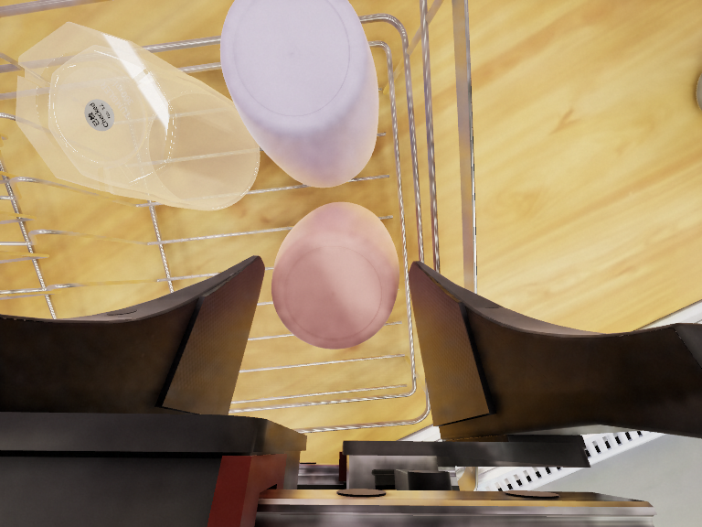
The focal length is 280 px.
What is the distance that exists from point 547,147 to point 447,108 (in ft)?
0.29

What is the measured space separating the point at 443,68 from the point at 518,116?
0.07 m

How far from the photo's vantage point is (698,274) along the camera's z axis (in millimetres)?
252

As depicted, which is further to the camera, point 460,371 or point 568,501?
point 460,371

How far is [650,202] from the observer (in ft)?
0.79

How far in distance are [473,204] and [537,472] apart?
0.41m

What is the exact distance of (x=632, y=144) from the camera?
230mm

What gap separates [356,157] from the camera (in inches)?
6.16

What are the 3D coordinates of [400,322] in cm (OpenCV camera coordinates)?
(4.2, 4.9, 23.4)

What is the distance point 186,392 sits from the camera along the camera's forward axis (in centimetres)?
8.2

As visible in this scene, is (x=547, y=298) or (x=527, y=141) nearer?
(x=527, y=141)

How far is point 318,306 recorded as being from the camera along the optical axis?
0.12m

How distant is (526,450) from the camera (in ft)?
0.23

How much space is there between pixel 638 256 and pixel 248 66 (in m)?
0.34

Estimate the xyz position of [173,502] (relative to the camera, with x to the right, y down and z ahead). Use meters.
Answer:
(-0.015, 0.021, 0.024)

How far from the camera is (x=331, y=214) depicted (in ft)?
0.45

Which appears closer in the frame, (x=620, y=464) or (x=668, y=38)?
(x=668, y=38)

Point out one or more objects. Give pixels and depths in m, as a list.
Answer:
- clear cup (77, 100): 0.120 m
- pink cup (354, 263): 0.115 m
- purple cup (305, 61): 0.100 m
- silver wire dish rack (425, 15): 0.142 m
